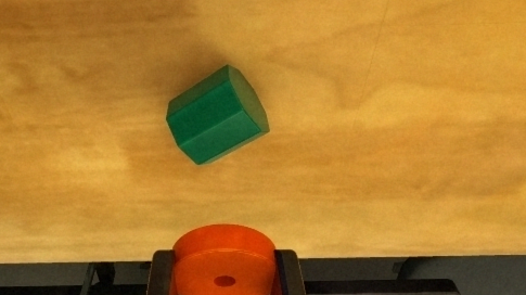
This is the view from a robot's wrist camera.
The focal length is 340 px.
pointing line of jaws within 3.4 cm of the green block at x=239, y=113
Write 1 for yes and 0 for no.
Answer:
1
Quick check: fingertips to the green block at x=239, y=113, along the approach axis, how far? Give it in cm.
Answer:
5.9
